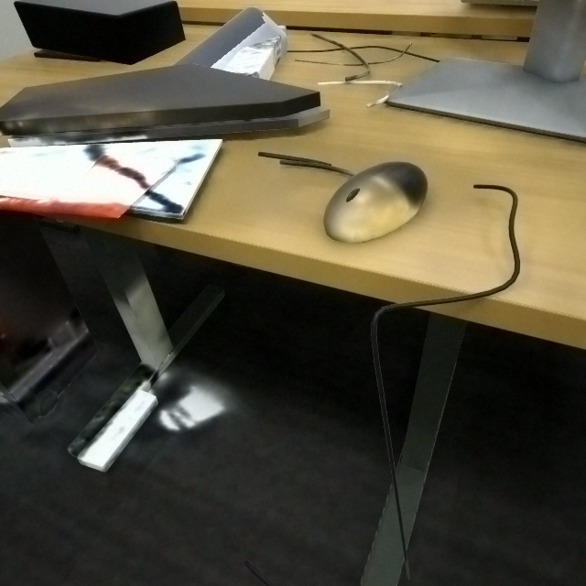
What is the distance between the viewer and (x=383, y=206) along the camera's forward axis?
1.106ft

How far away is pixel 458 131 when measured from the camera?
18.87 inches

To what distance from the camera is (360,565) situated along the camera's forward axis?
835mm

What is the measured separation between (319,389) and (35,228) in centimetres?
72.5

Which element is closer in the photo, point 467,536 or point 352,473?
point 467,536

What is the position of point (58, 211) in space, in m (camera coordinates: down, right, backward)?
(-0.068, -0.196, -0.387)

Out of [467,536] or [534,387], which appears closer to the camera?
[467,536]

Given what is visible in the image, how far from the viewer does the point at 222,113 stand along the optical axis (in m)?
0.478

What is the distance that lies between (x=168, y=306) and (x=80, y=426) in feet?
1.391

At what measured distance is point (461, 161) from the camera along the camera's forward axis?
430 mm

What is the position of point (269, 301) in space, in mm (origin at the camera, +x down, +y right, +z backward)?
(26, -69, -1378)

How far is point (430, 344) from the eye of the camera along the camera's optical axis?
0.687 metres

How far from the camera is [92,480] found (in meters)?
0.992

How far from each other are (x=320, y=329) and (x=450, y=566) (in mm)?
631

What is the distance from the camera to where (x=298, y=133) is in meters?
0.503

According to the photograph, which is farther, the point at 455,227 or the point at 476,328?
the point at 476,328

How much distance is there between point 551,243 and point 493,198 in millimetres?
68
